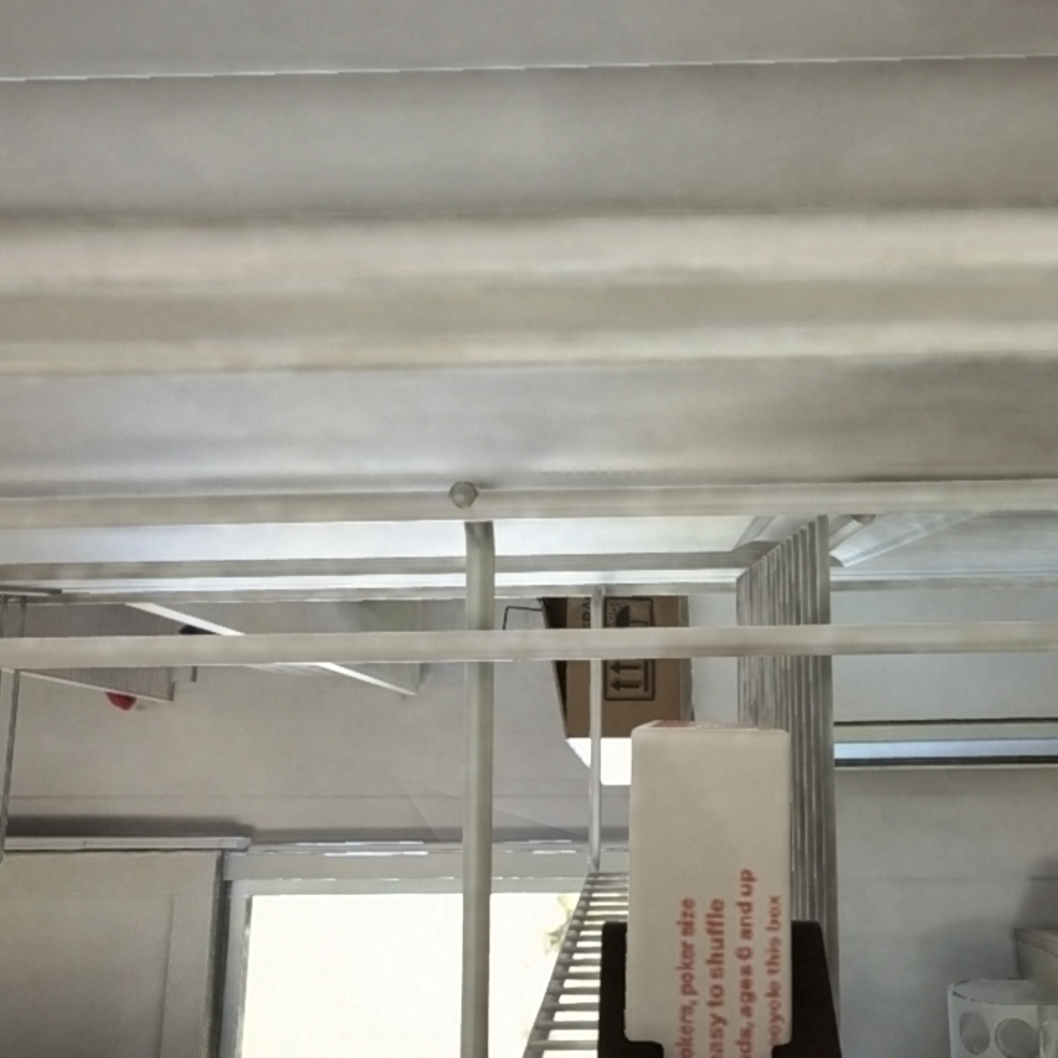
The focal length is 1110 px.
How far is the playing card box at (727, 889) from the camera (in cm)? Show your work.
Real size ≈ 1.6 cm
Endpoints: (627, 889), (790, 889)
Size in the image = 790 - 627 = 163 px
Distance from the camera = focal length · real size / size in the image = 1110 · 1.6 / 163 = 10.9 cm
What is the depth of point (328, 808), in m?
1.669
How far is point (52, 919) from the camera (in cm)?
157.8
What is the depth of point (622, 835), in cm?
164.8
